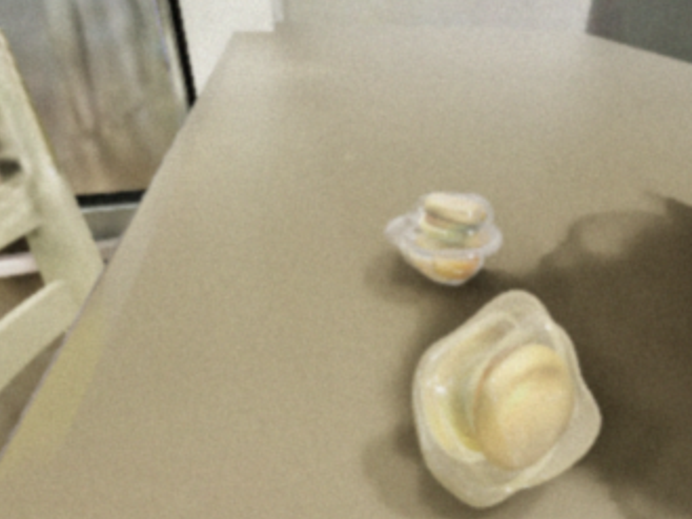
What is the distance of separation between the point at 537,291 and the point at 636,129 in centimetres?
25.5

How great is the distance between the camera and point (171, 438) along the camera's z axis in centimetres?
14.1

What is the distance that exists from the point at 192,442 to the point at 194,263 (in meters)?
0.09

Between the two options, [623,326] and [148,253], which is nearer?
[623,326]

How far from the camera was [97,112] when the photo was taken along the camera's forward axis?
2.357 feet

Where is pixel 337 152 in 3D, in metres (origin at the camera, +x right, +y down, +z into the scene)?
(-0.001, -0.071, 0.305)

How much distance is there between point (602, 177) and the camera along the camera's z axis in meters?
0.26

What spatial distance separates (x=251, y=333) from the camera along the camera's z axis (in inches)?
6.73

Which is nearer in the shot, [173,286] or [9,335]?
[173,286]

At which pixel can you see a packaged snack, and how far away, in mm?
(510, 406), 95 mm

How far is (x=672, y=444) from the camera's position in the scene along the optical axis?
4.64 inches

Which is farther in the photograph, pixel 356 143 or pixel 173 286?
pixel 356 143

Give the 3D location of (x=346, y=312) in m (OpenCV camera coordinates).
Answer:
(0.003, 0.018, 0.176)

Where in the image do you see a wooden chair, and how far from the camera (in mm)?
[70, 251], 511 mm

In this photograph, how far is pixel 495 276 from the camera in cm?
18.6

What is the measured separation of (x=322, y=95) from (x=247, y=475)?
1.155ft

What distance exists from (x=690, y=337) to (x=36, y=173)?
1.674ft

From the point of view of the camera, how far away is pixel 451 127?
343 mm

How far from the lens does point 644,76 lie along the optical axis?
49.5cm
